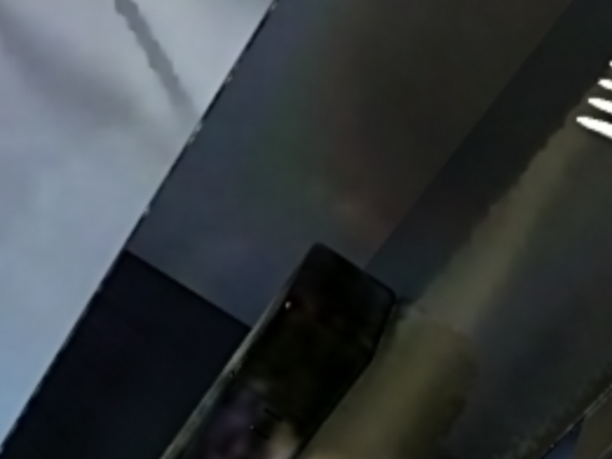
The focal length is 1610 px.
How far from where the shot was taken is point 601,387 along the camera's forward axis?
344 mm

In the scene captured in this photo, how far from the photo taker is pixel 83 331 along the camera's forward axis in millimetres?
1050

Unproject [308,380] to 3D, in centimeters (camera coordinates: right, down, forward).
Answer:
(0.2, 6.4, 69.3)

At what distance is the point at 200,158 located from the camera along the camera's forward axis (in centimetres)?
104.3

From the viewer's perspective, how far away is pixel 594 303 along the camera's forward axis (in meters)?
0.391

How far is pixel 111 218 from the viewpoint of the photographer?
0.639 meters

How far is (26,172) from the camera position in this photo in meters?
0.640

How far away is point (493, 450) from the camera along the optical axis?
15.74 inches

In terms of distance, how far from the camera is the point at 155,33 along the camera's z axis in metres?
0.574

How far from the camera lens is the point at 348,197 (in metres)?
1.021
